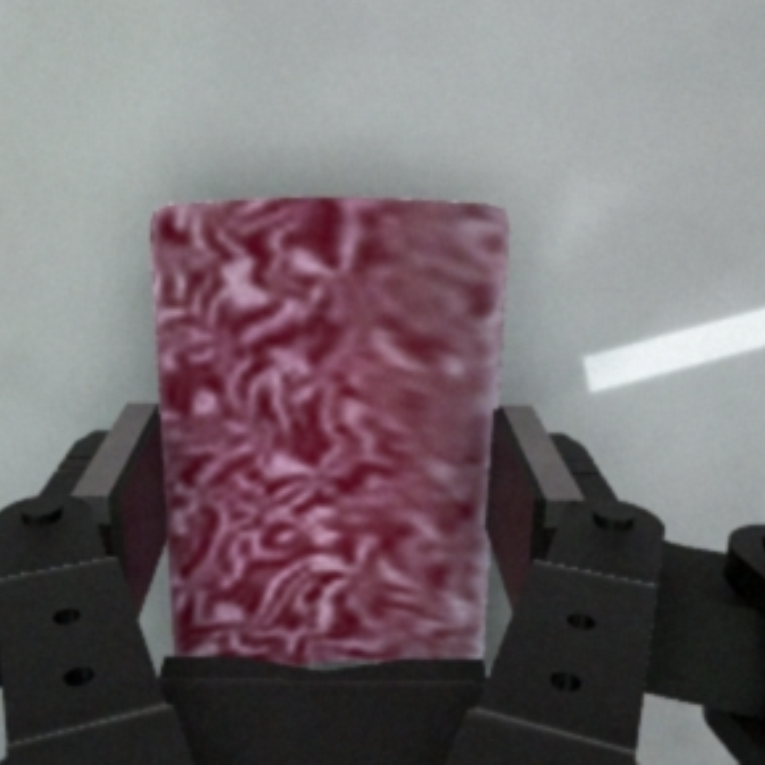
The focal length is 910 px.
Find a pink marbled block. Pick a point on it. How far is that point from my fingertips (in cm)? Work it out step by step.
Where the fingertips would meet: at (328, 464), depth ≈ 15.4 cm
Pink marbled block: at (317, 447), depth ≈ 15.7 cm
Ahead = object depth - fingertip depth = 15.7 - 15.4 = 0.3 cm
Right of the fingertips ≈ -0.2 cm
Down from the fingertips ≈ -0.3 cm
Straight-line distance = √(ahead² + right² + down²) = √(0.3² + (-0.2)² + (-0.3)²) = 0.5 cm
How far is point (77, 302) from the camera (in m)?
0.169
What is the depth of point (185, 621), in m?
0.159
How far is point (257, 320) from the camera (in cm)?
14.7
